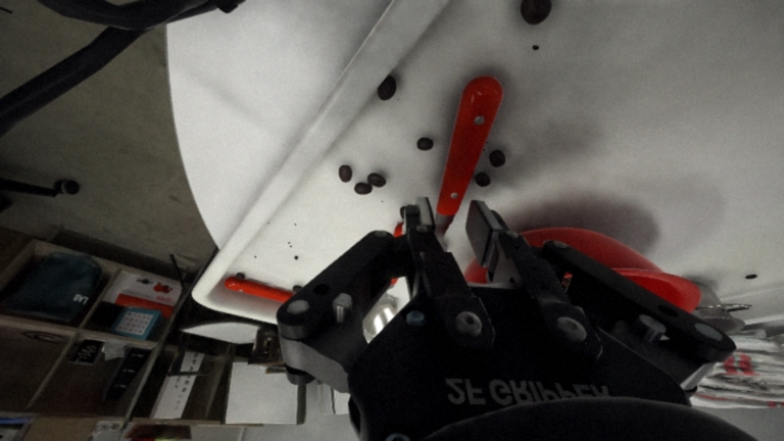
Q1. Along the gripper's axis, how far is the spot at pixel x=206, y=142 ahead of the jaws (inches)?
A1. about 0.4in

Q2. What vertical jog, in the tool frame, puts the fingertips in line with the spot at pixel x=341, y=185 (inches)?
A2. up 0.5in

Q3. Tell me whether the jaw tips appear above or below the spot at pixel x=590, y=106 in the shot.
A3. below

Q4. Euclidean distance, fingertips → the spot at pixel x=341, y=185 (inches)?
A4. about 2.6in

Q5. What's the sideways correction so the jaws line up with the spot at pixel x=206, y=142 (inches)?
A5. left 5.4in

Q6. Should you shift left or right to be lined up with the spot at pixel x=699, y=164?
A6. right

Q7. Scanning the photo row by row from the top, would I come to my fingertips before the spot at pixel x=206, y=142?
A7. no

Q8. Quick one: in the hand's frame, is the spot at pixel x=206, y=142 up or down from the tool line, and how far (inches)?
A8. up 1.6in

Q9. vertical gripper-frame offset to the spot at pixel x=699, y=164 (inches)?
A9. up 1.1in

